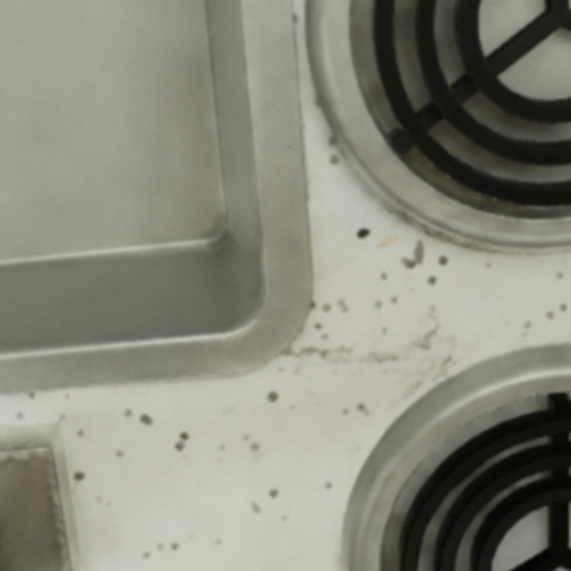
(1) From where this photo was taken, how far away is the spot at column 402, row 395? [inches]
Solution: 15.3 inches
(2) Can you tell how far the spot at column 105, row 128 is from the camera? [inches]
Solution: 16.7 inches
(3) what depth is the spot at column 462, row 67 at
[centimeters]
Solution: 35.3 centimeters
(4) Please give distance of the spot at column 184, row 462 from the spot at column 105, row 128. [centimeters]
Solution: 11.9 centimeters
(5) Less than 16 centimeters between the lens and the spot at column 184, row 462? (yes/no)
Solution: No
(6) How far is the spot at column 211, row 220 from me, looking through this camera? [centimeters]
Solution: 43.6 centimeters
